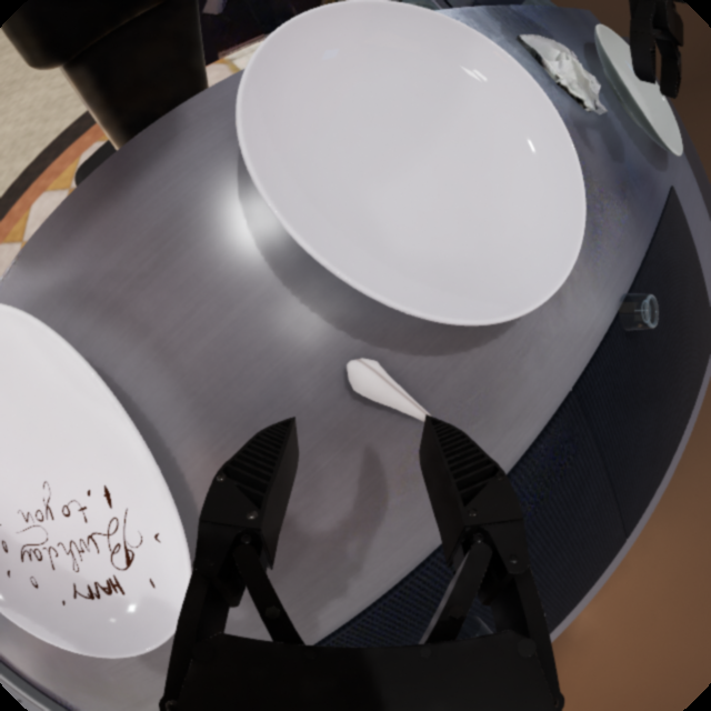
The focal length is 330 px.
What is the distance between the dark mat seen at [621, 412] and the white plate seen at [638, 113], measured point to point?
(1) 514 millimetres
(2) 341 millimetres
(3) 227 millimetres
=> (1) 514 millimetres
Which lies at a shorter distance from the camera: the crumpled white napkin seen at [560, 72] or pixel [99, 626]?
(1) the crumpled white napkin seen at [560, 72]
(2) pixel [99, 626]
=> (2) pixel [99, 626]
Can you tell how far pixel [124, 508] is from the camera?
(1) 189 millimetres
(2) 93 millimetres
=> (1) 189 millimetres
Pixel [311, 243] and the small glass seen at [636, 316]: which of them is farther from the lens?
(1) the small glass seen at [636, 316]
(2) pixel [311, 243]
=> (1) the small glass seen at [636, 316]
Is it the dark mat seen at [621, 412] or pixel [237, 581] that's farther from the camera?
(1) pixel [237, 581]
(2) the dark mat seen at [621, 412]
=> (2) the dark mat seen at [621, 412]
Depth of the white plate seen at [638, 113] from the viewer?
(1) 673 millimetres
(2) 315 millimetres
=> (2) 315 millimetres
In this image, is pixel [266, 672] over 100 millimetres away from the camera?
(1) Yes
(2) No
=> (2) No
Along the viewing direction, how far away is pixel [400, 223]?
(1) 333 millimetres
(2) 236 millimetres
=> (2) 236 millimetres
